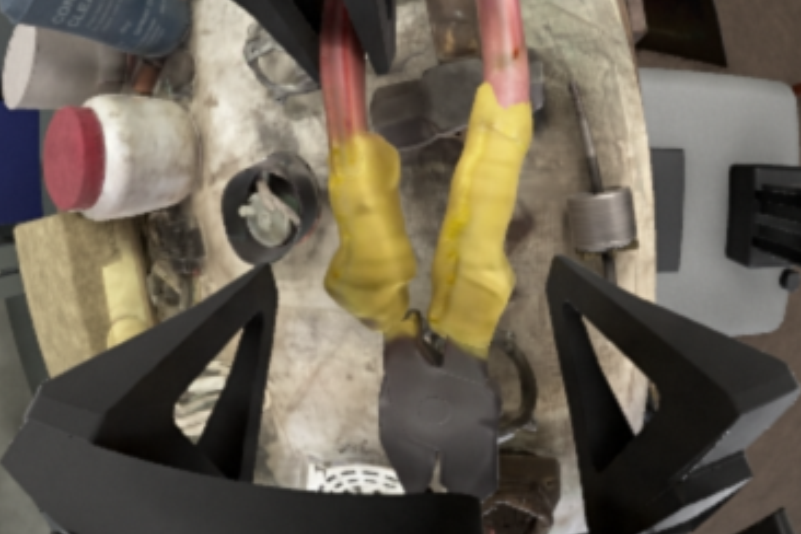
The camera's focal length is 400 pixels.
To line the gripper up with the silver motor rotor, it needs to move 4.2 in to the right.
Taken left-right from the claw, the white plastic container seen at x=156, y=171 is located 7.6 in to the left.
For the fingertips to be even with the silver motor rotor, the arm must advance 3.3 in.
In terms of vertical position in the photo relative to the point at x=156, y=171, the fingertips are further down.
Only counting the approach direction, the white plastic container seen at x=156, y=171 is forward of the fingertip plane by 6.2 in.
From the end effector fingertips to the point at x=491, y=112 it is 2.1 in.
